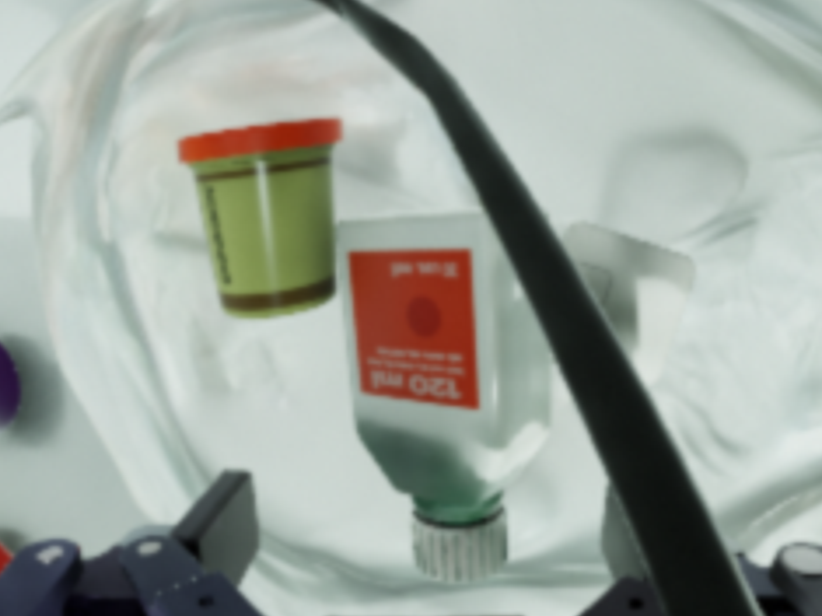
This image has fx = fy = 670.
Width-wise, the yellow tub located at (271, 211) comes in at 3.8cm.
The distance separating the white bottle located at (491, 386) and the yellow tub located at (271, 211) is roughly 7.7cm.
From the viewpoint of this photo, the white bottle located at (491, 386) is 17.3cm away.
